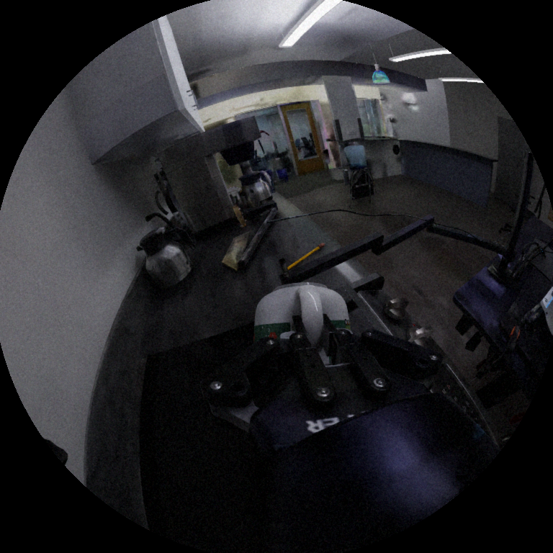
**Need depth of the coffee carafe @ [163, 266] from the camera. [centimeters] Round it. Reply in plain English.**
The distance between the lens and the coffee carafe @ [163, 266] is 57 cm.

**Depth reading at the pale yellow block @ [236, 253] in centimeters? Round it. Reply in plain English.**
The picture puts the pale yellow block @ [236, 253] at a depth of 63 cm.

**Between the spot at [459, 373] and the spot at [142, 348], which is nearer the lens? Reply in plain English.**
From the camera's viewpoint, the closer of the spot at [142, 348] and the spot at [459, 373] is the spot at [459, 373].

**Is the camera closer to the spot at [284, 287] than to the spot at [333, 264]? True or false?**
True

